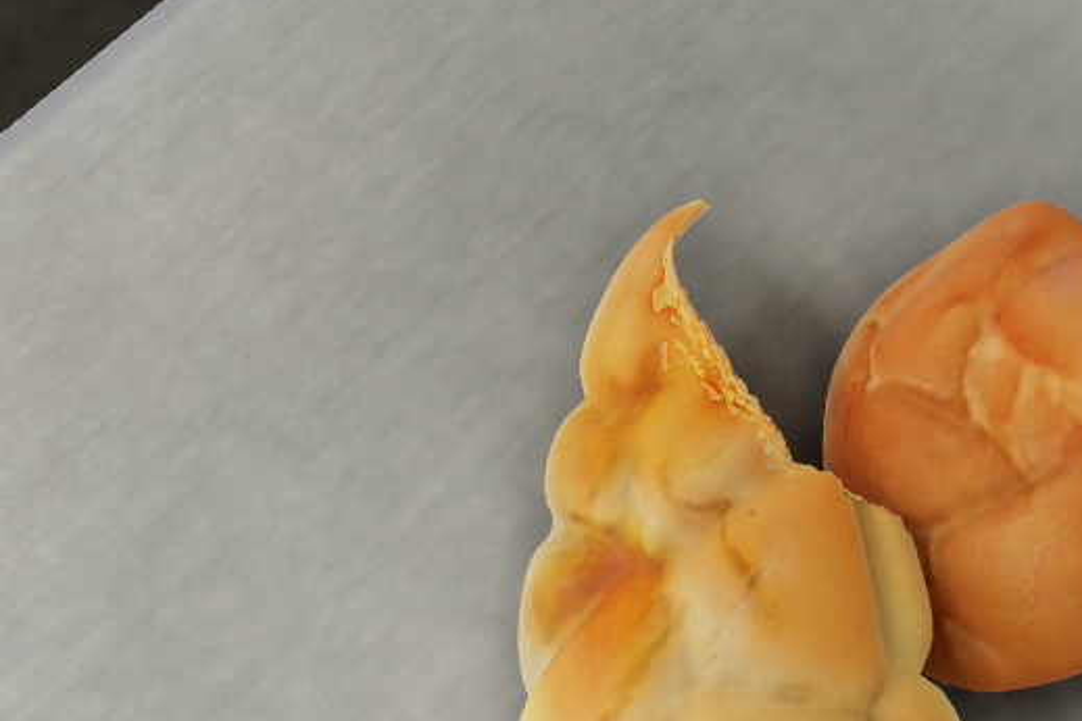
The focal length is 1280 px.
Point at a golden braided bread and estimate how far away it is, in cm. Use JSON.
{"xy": [695, 555], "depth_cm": 19.8}
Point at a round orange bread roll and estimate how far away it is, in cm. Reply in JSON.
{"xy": [1039, 363], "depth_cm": 20.1}
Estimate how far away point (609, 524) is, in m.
0.206
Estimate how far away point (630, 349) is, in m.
0.215
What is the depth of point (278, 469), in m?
0.254
